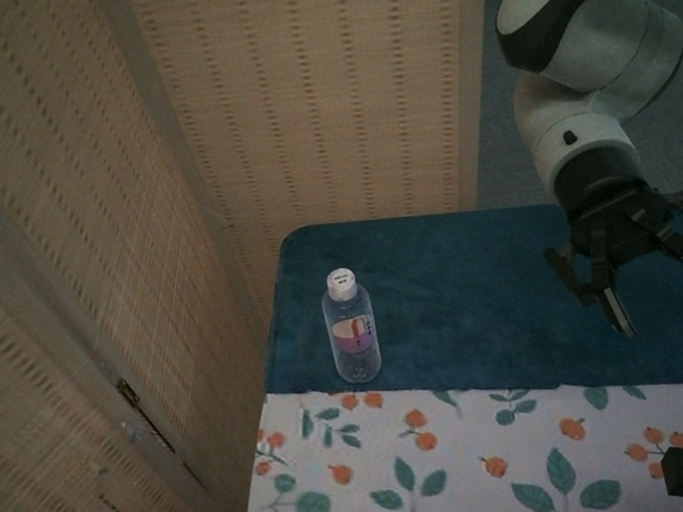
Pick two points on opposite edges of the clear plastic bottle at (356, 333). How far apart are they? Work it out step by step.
Actual size ≈ 5.5 cm
Edge pixels: (329, 339), (375, 329)
Apparent size = sqrt((375 - 329)^2 + (339 - 329)^2) = 47 px
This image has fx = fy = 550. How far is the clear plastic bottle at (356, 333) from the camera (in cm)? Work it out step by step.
Distance = focal length * actual size / apparent size = 550 * 5.5 / 47 = 64.4 cm
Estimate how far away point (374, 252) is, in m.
0.859
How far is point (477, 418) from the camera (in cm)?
64.8
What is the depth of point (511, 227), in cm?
85.5
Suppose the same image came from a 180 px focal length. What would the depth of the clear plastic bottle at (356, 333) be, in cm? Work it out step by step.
Distance = focal length * actual size / apparent size = 180 * 5.5 / 47 = 21.1 cm
